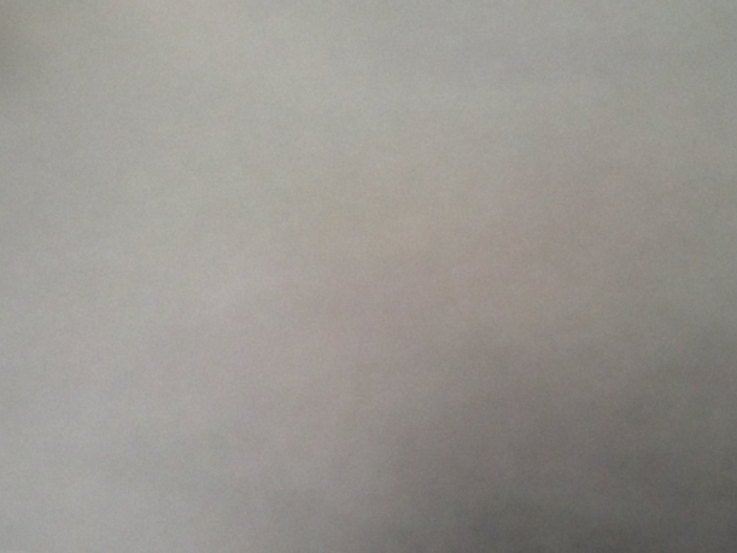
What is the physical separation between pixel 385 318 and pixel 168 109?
44 millimetres

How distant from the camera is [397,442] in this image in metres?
0.198

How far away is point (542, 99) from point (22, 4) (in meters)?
0.077

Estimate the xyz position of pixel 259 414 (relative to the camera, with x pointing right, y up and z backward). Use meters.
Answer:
(-0.015, -0.019, -0.199)

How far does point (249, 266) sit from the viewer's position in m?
0.203

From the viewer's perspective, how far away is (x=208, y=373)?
0.200 m

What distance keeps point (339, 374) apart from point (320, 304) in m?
0.010

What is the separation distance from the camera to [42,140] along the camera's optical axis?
208mm

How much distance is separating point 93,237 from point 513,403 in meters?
0.064

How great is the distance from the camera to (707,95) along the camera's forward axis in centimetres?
20.9

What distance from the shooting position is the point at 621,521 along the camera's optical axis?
19.5 centimetres

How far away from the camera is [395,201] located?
0.674 ft

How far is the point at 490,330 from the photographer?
201 mm

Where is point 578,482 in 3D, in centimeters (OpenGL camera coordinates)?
(2.9, -2.8, -19.6)

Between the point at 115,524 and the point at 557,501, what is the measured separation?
0.060m

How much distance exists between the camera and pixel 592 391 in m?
0.199

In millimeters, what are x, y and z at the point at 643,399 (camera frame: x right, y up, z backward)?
(38, -17, -199)

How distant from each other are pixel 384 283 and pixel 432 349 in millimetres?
12
